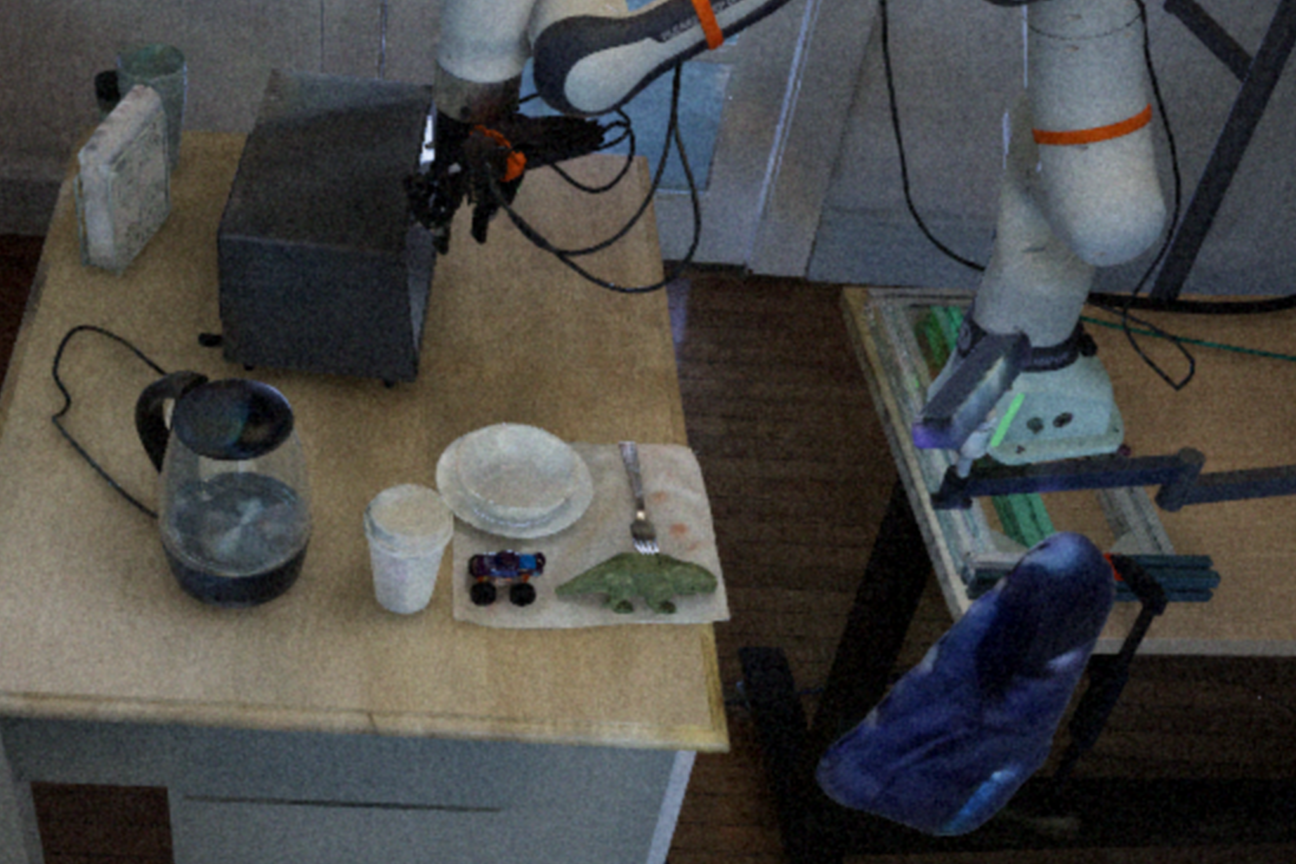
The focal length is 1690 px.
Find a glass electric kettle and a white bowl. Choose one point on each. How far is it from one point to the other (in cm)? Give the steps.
Glass electric kettle: pixel (256, 499), depth ≈ 163.3 cm
White bowl: pixel (529, 463), depth ≈ 189.0 cm
Difference in the image plane ≈ 28.6 cm
Depth difference = 189.0 − 163.3 = 25.7 cm
Distance = √(difference in the image plane² + depth difference²) = √(28.6² + 25.7²) = 38.5 cm
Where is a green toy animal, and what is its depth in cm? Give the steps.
Pixel: (662, 572)
Edge pixels: (561, 583), (717, 583)
Size in the image = 717 − 561 = 156 px
Real size ≈ 16.0 cm
Distance from the camera = focal length × real size ÷ size in the image = 1690 × 16.0 ÷ 156 = 173.3 cm
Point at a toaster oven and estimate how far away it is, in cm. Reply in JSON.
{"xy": [300, 272], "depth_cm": 187.1}
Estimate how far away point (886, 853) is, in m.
2.532
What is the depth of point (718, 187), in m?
3.579
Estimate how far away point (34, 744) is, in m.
1.704
